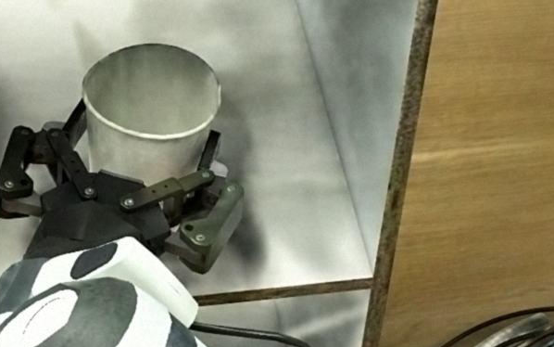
**Question:** Distance from camera to the spot at (331, 229): does it exceed 0.7 m? Reply YES or NO.
**Answer:** YES

**Question:** Distance from camera to the spot at (85, 163): does it exceed 4 m? Reply YES or NO.
**Answer:** NO

**Question:** Can you estimate how far the spot at (331, 229) is from the spot at (486, 309)? Tell me briefly.
**Answer:** Roughly 0.40 m in a straight line.

